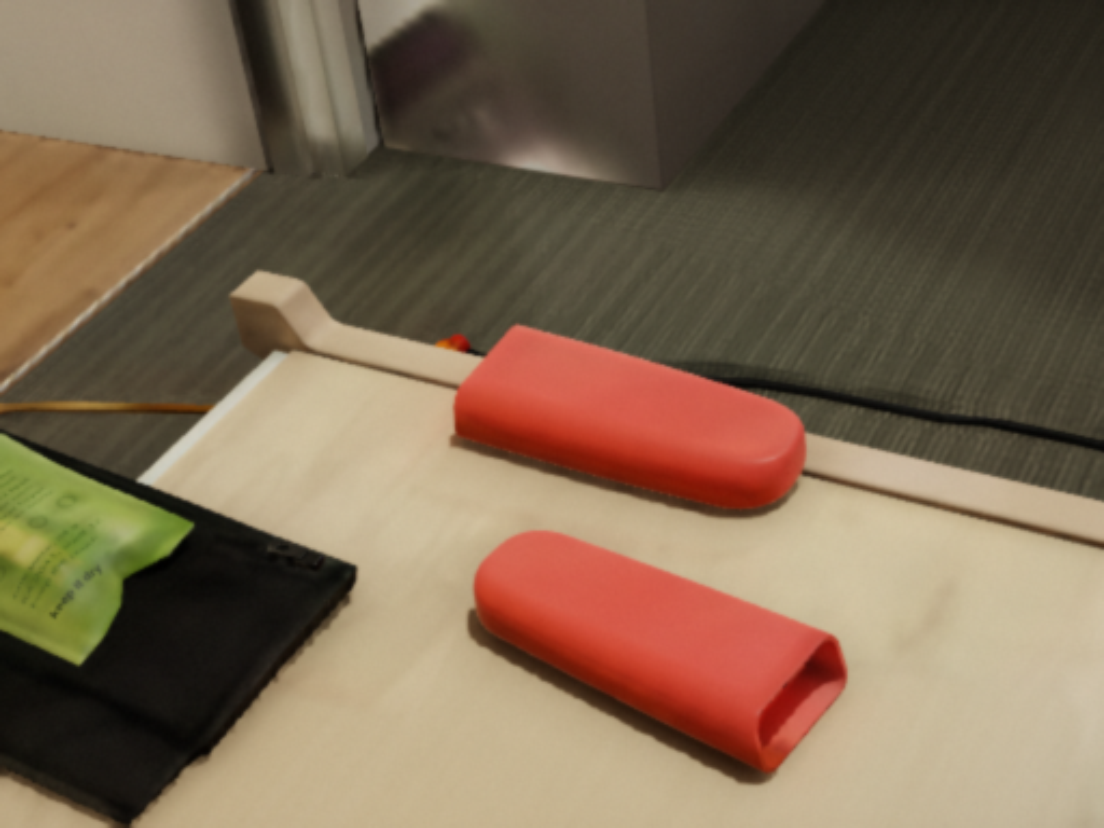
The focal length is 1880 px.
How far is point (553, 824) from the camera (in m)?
0.493
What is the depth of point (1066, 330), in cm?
182.5
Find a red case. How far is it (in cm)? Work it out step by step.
Location: (635, 650)
Edges: (490, 554), (823, 715)
Apparent span = √((823 - 490)² + (715 - 554)²) = 370 px
Real span ≈ 10.9 cm
Depth = focal length × real span / apparent span = 1880 × 10.9 / 370 = 55.4 cm
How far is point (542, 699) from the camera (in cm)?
53.0
